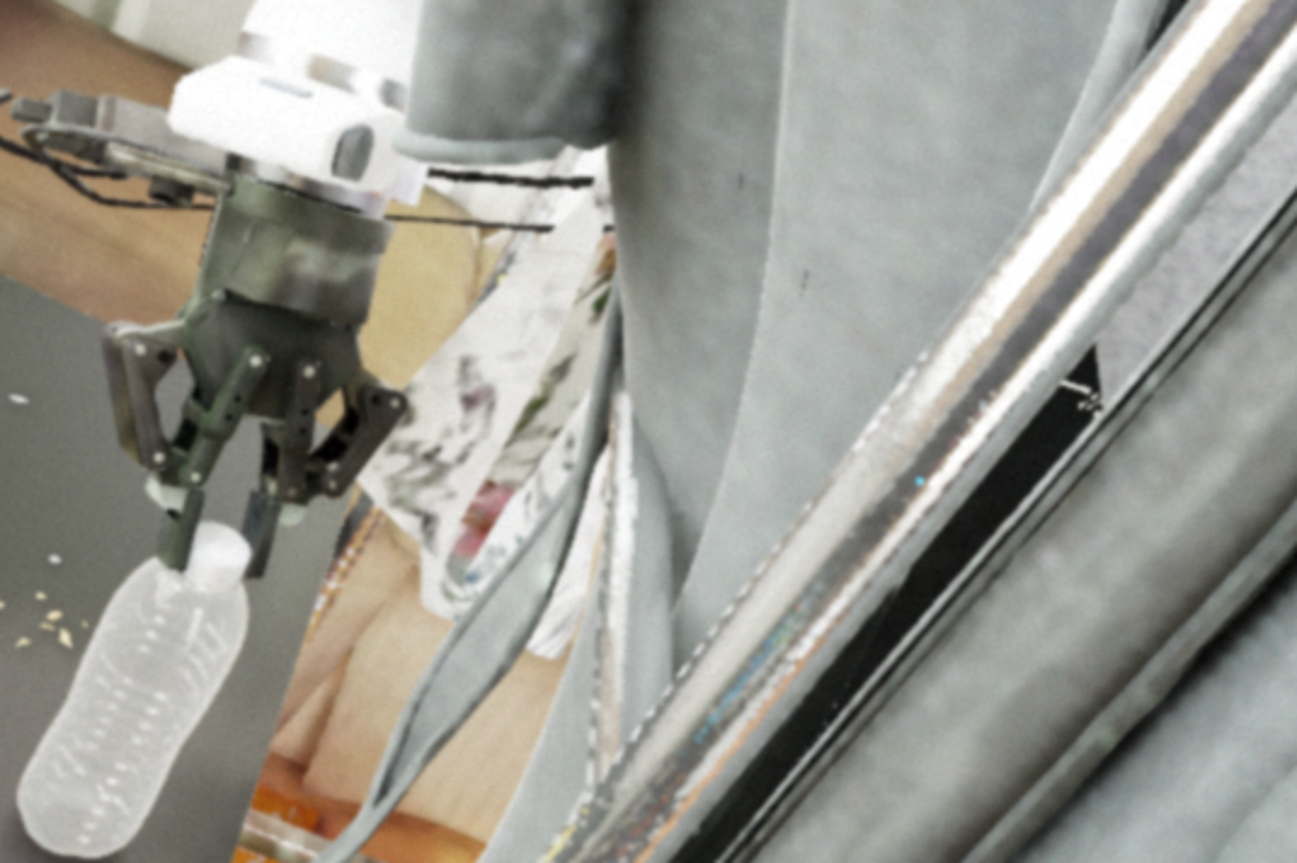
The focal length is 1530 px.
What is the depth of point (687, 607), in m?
0.44
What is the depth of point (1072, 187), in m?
0.27
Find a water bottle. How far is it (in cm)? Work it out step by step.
Position in the image: (192, 641)
Edge pixels: (75, 681), (186, 736)
Span in the image = √((186 − 75)² + (736 − 681)²) = 124 px
True span ≈ 5.6 cm
Distance = focal length × true span / span in the image = 1530 × 5.6 / 124 = 69.1 cm
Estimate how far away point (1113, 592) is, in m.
0.32
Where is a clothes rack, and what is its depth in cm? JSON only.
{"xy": [1162, 163], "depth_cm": 26.4}
